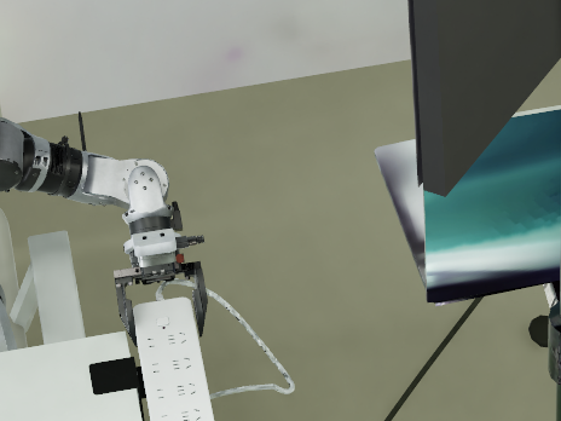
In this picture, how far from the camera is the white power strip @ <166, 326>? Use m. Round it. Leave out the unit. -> 3.2
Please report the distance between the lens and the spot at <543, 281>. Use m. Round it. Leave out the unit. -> 3.0
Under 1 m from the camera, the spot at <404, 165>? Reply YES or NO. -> NO
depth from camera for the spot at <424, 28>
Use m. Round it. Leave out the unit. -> 2.5
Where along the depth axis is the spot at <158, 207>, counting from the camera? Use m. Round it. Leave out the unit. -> 3.2
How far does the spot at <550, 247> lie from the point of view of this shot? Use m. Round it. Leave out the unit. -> 3.0
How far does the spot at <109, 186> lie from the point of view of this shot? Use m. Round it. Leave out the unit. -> 3.2
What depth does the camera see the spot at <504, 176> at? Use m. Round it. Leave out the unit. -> 2.9
